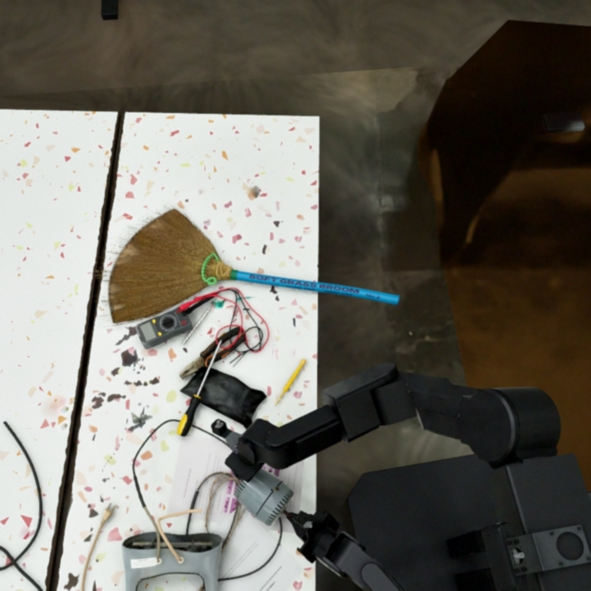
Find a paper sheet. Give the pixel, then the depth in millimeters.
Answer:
[244, 546], 1568 millimeters

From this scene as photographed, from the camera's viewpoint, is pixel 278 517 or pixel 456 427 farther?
pixel 278 517

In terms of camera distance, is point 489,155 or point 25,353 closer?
point 25,353

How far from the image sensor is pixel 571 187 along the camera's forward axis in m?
2.814

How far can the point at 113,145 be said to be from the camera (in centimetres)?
200.2

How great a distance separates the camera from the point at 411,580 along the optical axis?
78.47 inches

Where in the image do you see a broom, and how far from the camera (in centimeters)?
[149, 282], 181.3 centimeters

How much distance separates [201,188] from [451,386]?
98.3 centimetres

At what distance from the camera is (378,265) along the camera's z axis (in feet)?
8.752

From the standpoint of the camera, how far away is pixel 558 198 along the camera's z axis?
9.165ft

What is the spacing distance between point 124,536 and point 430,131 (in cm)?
206.8

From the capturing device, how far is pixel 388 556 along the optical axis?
6.621 ft

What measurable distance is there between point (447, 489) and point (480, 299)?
806 mm

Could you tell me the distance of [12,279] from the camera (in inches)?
72.00

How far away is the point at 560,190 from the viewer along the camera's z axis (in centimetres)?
280.8

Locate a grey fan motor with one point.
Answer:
[263,515]

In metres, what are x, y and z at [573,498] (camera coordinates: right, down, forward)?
(0.421, 0.307, 1.045)

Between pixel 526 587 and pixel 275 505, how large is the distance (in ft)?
2.175

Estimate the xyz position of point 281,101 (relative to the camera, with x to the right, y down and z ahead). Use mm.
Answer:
(-61, -834, 2975)

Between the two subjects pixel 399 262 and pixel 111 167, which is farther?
pixel 399 262
